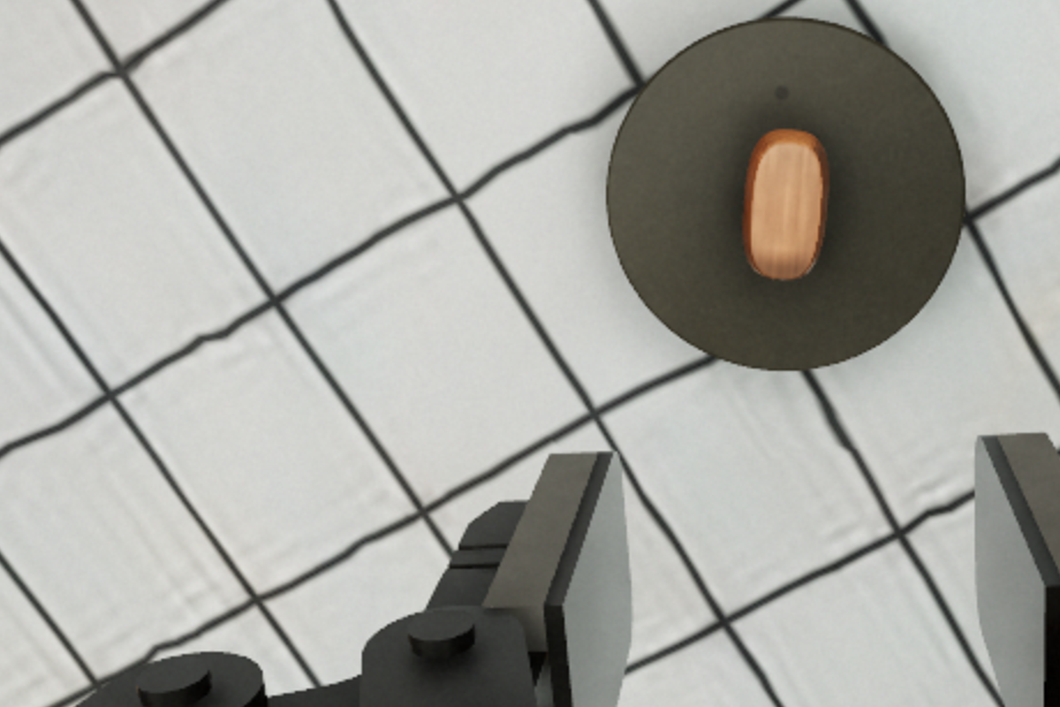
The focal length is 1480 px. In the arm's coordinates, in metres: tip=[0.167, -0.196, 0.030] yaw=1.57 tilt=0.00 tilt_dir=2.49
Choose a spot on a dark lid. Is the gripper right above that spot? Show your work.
Dark lid: at (830, 224)
Spot straight below the gripper: (788, 286)
Gap right in the picture ≈ 0.007 m
Gap up in the picture ≈ 0.010 m
Picture right, in the arm's axes = (cos(yaw), sin(yaw)) = (cos(1.57), sin(1.57)) = (0.001, 1.000)
Picture up, in the arm's axes = (-sin(yaw), cos(yaw)) = (-1.000, 0.001)
Move = gap right × picture right + gap up × picture up = 0.007 × (0.001, 1.000) + 0.010 × (-1.000, 0.001) = (-0.010, 0.007) m
Goal = tip + move = (0.167, -0.196) + (-0.010, 0.007) = (0.157, -0.189) m
Distance to move = √((-0.010)² + 0.007²) = 0.012 m
Lined up (within 0.02 m)? 0.012 < 0.02, so yes
